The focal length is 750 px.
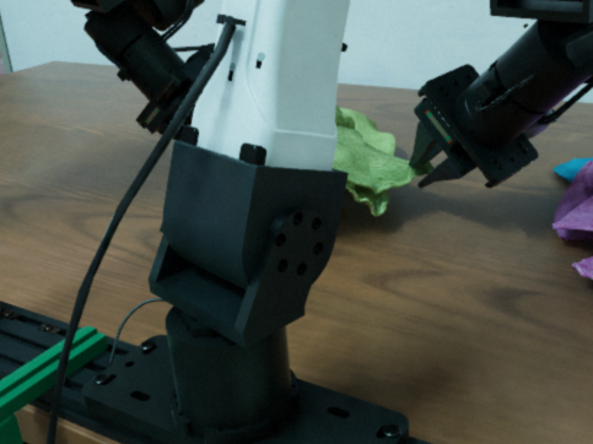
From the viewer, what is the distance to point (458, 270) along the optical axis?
1.978 ft

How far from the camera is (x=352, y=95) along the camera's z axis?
112.7cm

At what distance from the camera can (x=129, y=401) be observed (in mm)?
432

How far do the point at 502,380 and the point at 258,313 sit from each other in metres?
0.19

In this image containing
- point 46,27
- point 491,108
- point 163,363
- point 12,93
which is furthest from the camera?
point 46,27

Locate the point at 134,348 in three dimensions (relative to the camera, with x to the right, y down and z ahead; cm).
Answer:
(-10.2, 8.0, 48.1)

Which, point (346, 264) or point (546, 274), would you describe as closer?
point (546, 274)

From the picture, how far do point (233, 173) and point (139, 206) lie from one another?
1.476ft

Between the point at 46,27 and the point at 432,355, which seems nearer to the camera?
the point at 432,355

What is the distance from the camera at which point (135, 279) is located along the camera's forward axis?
0.63 meters

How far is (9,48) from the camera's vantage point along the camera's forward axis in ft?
5.39

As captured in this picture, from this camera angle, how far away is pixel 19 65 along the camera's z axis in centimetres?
164.8

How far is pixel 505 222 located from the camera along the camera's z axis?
67.8 centimetres

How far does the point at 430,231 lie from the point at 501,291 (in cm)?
12.0

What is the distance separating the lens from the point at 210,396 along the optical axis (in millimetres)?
383

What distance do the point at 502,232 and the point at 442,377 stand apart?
0.22m

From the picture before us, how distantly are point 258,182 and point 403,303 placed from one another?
25.4cm

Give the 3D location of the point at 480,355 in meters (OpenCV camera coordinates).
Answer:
(0.121, 0.087, 0.496)

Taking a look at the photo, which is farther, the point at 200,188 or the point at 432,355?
the point at 432,355

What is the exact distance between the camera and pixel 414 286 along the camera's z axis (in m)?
0.58

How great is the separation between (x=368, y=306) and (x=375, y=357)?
2.63 inches

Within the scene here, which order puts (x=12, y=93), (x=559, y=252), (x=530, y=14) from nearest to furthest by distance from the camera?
1. (x=530, y=14)
2. (x=559, y=252)
3. (x=12, y=93)

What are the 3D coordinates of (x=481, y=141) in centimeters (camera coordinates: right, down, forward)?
(15.0, -6.5, 60.6)
